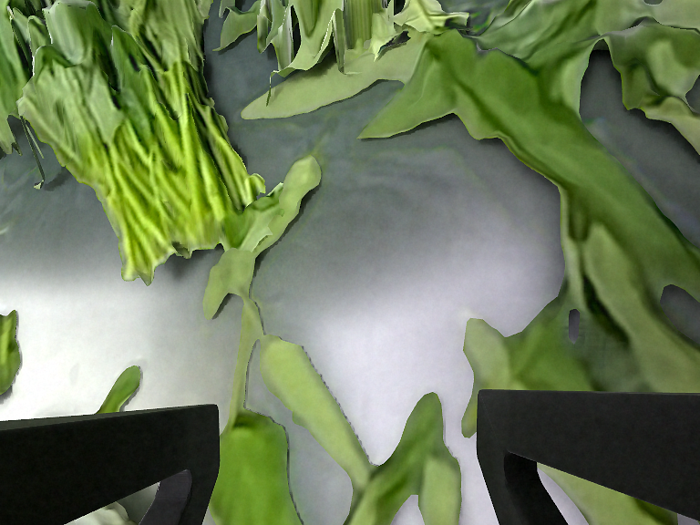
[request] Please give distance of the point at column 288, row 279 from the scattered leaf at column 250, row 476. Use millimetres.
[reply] 131
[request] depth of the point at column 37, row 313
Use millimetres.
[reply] 392
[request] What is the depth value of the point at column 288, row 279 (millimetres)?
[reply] 284
